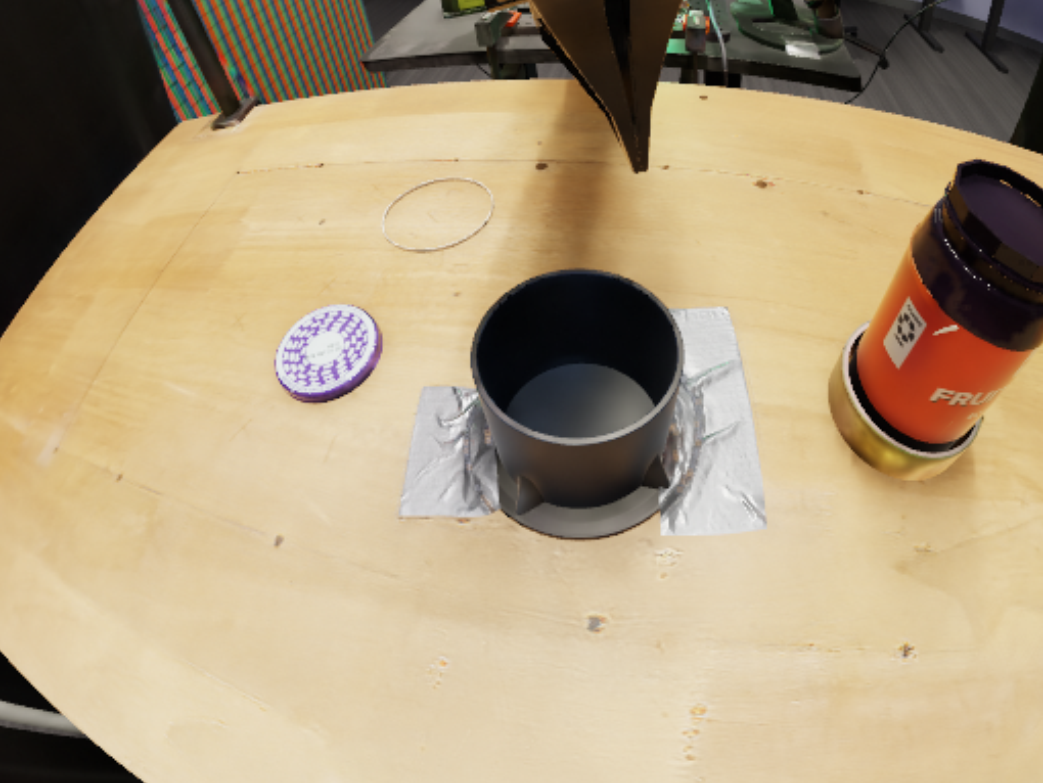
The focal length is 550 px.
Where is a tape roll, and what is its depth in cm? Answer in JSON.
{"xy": [911, 467], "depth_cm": 19.4}
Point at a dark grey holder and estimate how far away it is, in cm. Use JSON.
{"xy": [575, 461], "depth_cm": 18.8}
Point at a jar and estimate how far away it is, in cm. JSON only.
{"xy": [988, 319], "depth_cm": 13.2}
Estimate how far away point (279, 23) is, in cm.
108.8
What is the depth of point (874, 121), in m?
0.369
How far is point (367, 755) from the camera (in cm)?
18.1
